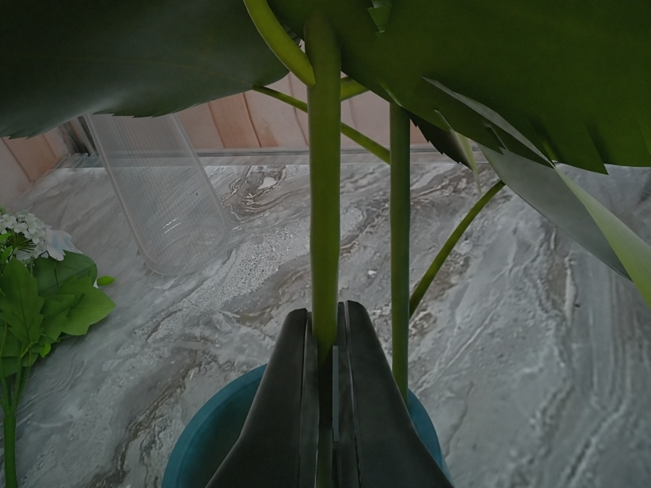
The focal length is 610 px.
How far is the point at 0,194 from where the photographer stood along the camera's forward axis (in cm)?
75.8

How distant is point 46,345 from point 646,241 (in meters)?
0.483

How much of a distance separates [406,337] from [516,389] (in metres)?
0.291

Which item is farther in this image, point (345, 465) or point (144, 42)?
point (144, 42)

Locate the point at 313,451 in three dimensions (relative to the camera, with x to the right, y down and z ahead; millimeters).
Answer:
(-1, 24, 70)

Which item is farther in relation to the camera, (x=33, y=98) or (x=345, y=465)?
(x=33, y=98)

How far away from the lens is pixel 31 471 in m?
0.427

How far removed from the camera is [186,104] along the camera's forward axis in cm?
14.9

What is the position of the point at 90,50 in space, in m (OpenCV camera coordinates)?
(-0.039, -0.032, 0.101)

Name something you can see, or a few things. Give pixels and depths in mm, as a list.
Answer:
- clear vase [180,192]: 513 mm
- mixed flower bouquet [37,302]: 470 mm

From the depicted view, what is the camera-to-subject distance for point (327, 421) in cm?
10.3

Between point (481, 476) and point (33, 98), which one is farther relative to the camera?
point (481, 476)

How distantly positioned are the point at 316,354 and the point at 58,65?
6.3 cm

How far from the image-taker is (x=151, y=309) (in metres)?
0.533

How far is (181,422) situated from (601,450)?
0.903ft

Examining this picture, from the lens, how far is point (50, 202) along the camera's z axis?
2.347 ft

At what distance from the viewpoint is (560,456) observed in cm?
35.9

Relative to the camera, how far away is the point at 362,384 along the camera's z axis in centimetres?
7.9
